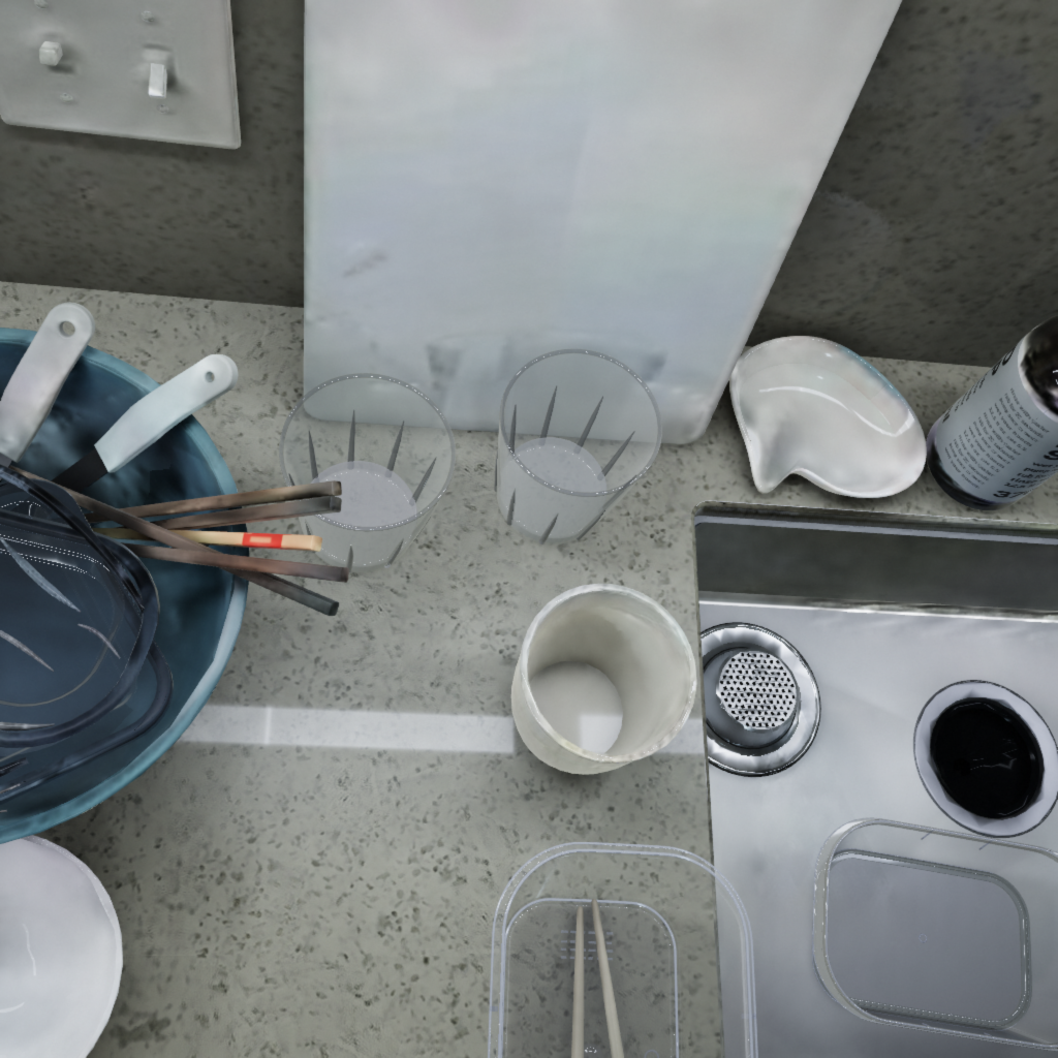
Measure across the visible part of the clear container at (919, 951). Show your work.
Real size ≈ 12.9 cm
Opposite edges: (925, 1030), (956, 831)
Apparent size = √((956 - 925)² + (1030 - 831)²) = 201 px
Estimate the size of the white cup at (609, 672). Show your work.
Real size ≈ 9.8 cm
Opposite edges: (511, 706), (689, 646)
Apparent size = √((689 - 511)² + (706 - 646)²) = 188 px
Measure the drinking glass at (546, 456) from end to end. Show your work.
Real size ≈ 11.3 cm
Opposite edges: (499, 505), (633, 370)
Apparent size = √((633 - 499)² + (505 - 370)²) = 190 px
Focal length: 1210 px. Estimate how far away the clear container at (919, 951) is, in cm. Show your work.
Depth = focal length × real size / apparent size = 1210 × 12.9 / 201 = 77.7 cm
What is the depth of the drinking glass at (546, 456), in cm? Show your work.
Depth = focal length × real size / apparent size = 1210 × 11.3 / 190 = 72.0 cm
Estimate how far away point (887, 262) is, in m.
0.724
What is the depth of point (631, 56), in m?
0.531
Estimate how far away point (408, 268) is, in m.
0.633
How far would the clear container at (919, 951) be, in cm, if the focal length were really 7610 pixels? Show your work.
Depth = focal length × real size / apparent size = 7610 × 12.9 / 201 = 488.4 cm
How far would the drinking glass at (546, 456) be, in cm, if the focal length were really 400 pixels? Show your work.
Depth = focal length × real size / apparent size = 400 × 11.3 / 190 = 23.8 cm
